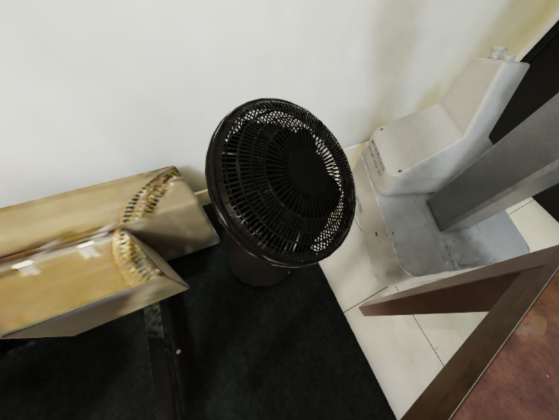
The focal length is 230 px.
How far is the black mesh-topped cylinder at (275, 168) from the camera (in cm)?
37.7
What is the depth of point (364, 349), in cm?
77.2
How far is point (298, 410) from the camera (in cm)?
66.4
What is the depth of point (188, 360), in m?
0.688
